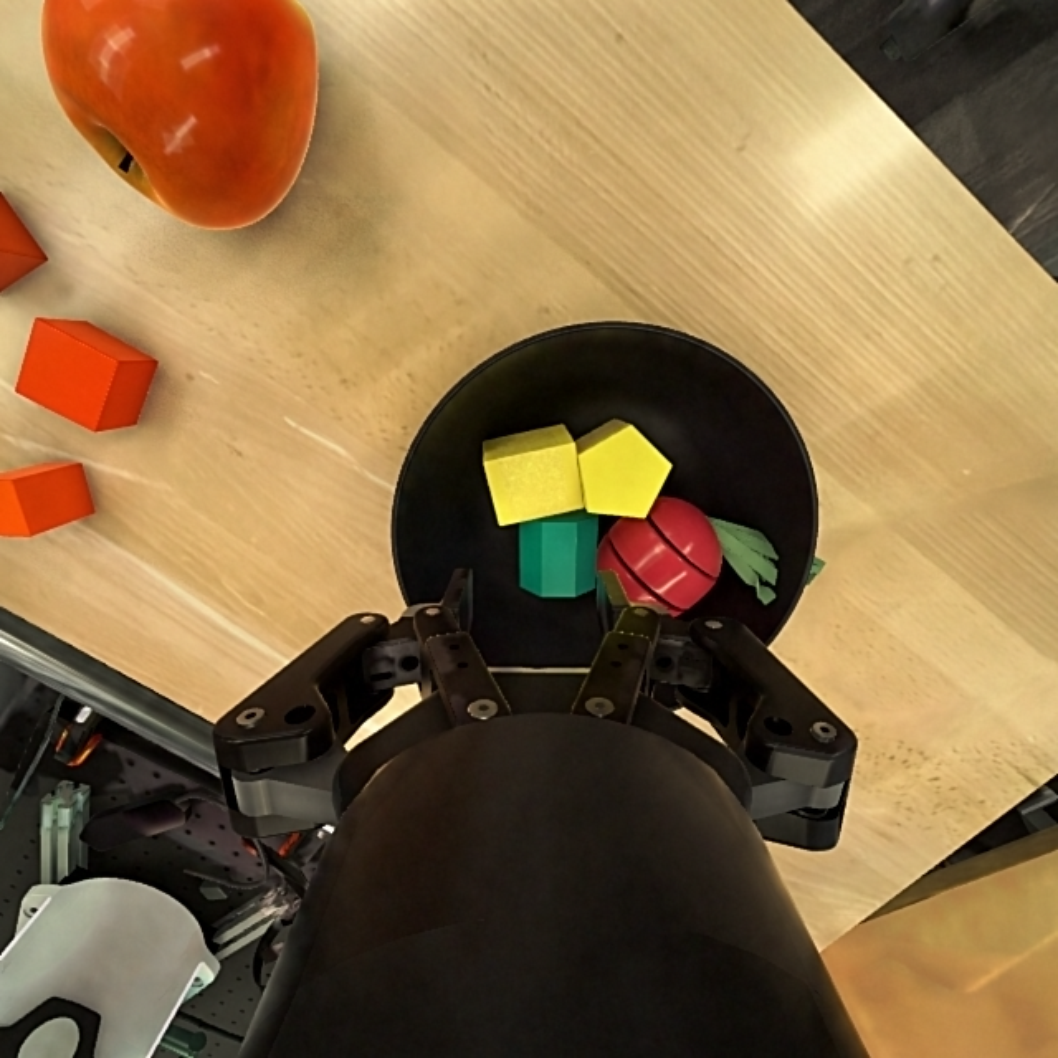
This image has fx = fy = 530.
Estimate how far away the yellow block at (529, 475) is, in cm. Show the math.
Physical span: about 3.9 cm
Edge pixels: (488, 484), (578, 465)
Span in pixels = sqrt((578 - 488)^2 + (484 - 465)^2) = 92 px
Depth = focal length * physical span / span in pixels = 530 * 3.9 / 92 = 22.5 cm
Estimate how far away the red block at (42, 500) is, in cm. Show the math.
Physical span: about 3.3 cm
Edge pixels: (34, 464), (49, 530)
Span in pixels = sqrt((49 - 34)^2 + (530 - 464)^2) = 68 px
Depth = focal length * physical span / span in pixels = 530 * 3.3 / 68 = 25.7 cm
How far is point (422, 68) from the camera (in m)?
0.218
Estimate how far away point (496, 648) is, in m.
0.257
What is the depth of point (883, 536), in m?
0.280
